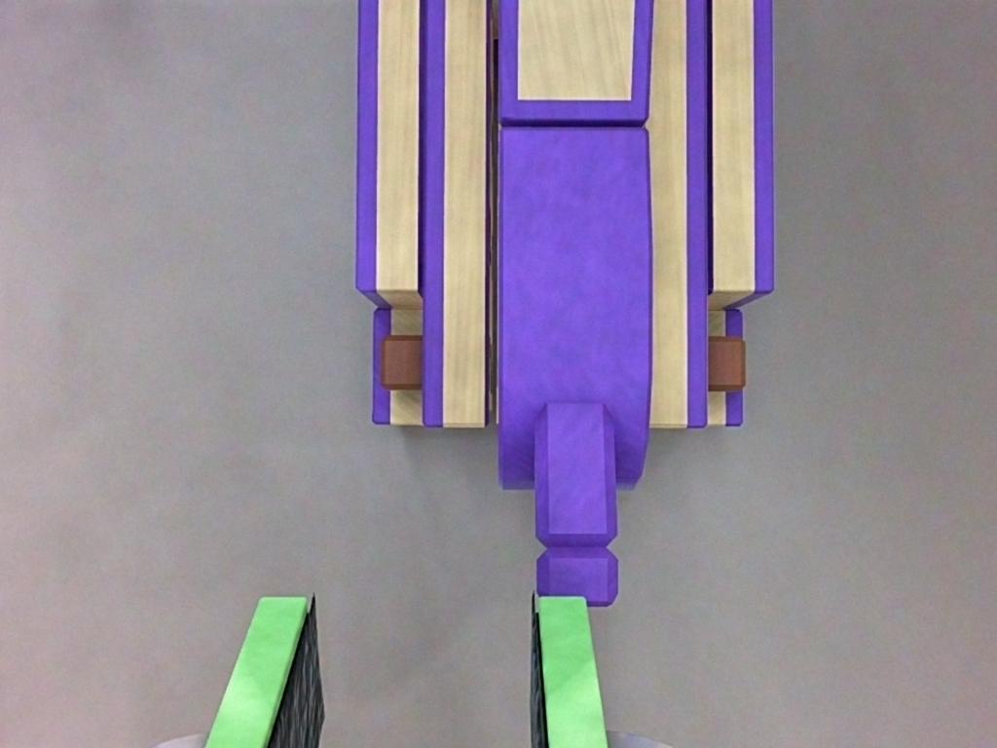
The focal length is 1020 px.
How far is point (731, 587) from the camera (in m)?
0.333
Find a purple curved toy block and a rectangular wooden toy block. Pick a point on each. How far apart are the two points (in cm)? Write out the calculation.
Purple curved toy block: pixel (561, 353), depth ~ 20.6 cm
Rectangular wooden toy block: pixel (745, 239), depth ~ 24.1 cm
Gap across the image ~ 5.3 cm
Depth gap = 24.1 - 20.6 = 3.5 cm
Straight-line distance = sqrt(gap across the image**2 + depth gap**2) = sqrt(5.3**2 + 3.5**2) = 6.4 cm
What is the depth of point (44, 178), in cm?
33.9
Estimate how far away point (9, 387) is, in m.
0.337
